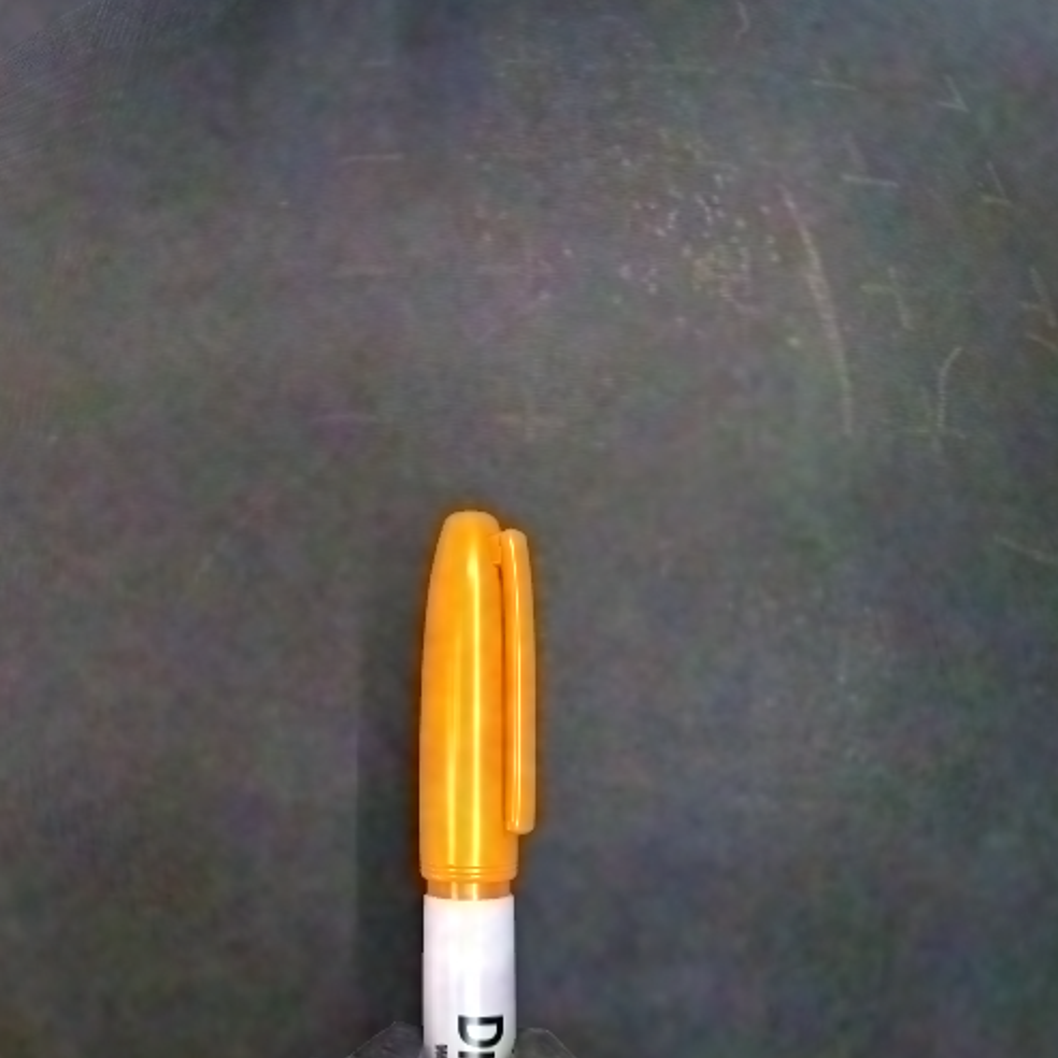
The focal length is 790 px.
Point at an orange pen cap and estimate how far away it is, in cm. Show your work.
Location: (478, 721)
Endpoints: (422, 697), (535, 697)
Apparent size = 535 - 422 = 113 px
Real size ~ 1.5 cm
Distance from the camera = focal length * real size / apparent size = 790 * 1.5 / 113 = 10.5 cm
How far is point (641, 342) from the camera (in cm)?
18.1
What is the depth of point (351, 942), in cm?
13.7
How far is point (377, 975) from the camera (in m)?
0.134
